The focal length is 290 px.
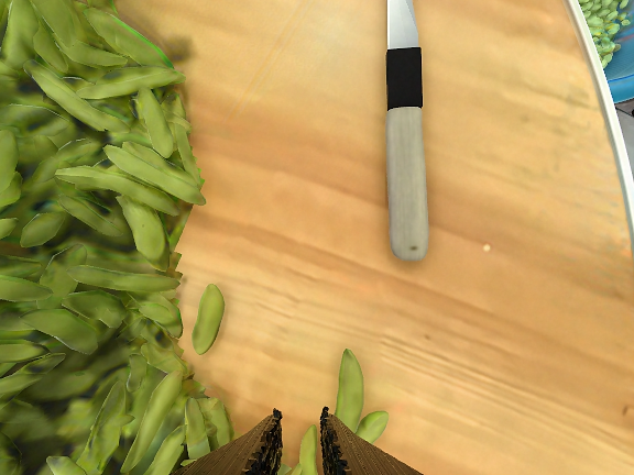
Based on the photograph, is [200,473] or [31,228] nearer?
[200,473]

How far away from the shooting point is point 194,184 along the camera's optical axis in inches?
6.03

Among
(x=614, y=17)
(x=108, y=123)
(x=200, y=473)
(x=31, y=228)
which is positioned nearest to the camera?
(x=200, y=473)

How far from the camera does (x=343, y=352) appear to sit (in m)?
0.16

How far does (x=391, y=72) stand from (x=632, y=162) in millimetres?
909

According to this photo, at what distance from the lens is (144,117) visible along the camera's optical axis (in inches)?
5.93

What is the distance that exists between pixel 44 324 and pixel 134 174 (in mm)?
76

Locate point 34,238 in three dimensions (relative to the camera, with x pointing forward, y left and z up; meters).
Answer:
(0.125, 0.125, 0.000)

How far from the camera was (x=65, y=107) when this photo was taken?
0.14m

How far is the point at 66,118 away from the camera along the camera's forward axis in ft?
0.49

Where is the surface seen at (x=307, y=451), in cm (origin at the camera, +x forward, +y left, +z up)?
(15.9, 0.5, -11.6)

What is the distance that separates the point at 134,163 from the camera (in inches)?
5.50

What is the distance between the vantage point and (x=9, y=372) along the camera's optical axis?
128 mm

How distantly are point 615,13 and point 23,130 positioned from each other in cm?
64.0

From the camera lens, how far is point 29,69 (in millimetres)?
138

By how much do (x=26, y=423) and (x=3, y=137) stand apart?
13.0cm

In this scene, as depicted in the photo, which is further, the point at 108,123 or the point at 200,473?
the point at 108,123
